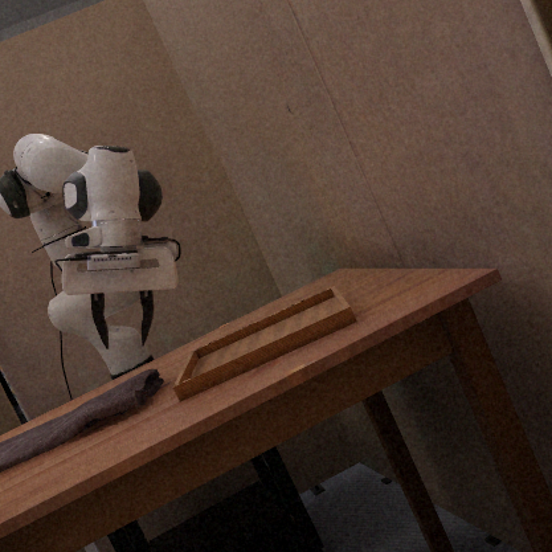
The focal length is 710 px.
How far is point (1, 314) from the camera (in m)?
2.186
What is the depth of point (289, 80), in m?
1.527
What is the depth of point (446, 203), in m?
1.128
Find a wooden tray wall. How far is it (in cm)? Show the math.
Location: (228, 369)
Edge pixels: (180, 389), (347, 313)
Size in pixels = sqrt((347 - 180)^2 + (389 - 313)^2) = 183 px
True size: about 27.2 cm
Distance from the camera = focal length * true size / size in pixels = 710 * 27.2 / 183 = 105.5 cm
